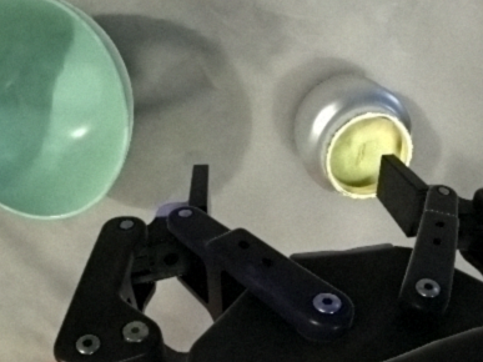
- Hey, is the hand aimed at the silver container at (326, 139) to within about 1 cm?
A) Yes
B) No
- B
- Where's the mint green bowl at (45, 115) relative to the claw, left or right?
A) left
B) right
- A
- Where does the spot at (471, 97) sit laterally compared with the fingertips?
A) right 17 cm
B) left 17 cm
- A
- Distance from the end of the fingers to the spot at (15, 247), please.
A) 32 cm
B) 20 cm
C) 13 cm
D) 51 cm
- A
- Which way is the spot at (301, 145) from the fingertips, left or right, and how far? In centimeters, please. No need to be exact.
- Right 2 cm
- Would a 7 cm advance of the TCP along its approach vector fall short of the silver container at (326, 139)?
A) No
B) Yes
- A
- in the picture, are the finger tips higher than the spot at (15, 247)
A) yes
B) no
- A
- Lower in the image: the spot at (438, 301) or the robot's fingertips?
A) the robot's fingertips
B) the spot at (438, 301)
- B
